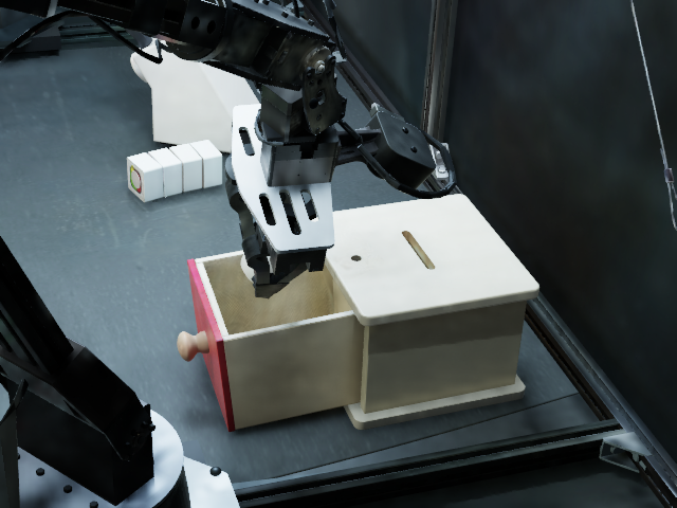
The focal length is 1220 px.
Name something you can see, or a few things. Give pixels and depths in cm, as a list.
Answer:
- small white block (140, 168): 121.6 cm
- wooden drawer box (390, 292): 92.9 cm

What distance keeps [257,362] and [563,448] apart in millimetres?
243

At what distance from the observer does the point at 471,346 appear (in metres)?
0.963

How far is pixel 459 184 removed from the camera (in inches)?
50.28

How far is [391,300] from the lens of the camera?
36.25 inches

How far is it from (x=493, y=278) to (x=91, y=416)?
0.385 meters

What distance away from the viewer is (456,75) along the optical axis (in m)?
1.234

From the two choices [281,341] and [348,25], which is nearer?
[281,341]

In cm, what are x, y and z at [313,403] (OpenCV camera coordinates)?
(-2.0, 11.8, 95.7)

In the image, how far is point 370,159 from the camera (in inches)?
33.54

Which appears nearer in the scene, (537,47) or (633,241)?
(633,241)

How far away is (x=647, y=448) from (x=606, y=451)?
0.103ft

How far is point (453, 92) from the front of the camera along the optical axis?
1248 mm

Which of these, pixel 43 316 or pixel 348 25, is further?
pixel 348 25

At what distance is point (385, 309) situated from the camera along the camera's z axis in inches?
35.83

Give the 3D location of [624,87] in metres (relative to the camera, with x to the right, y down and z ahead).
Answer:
(0.219, -0.128, 0.930)

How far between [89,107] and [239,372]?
1.929 ft

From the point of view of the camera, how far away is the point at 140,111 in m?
1.400
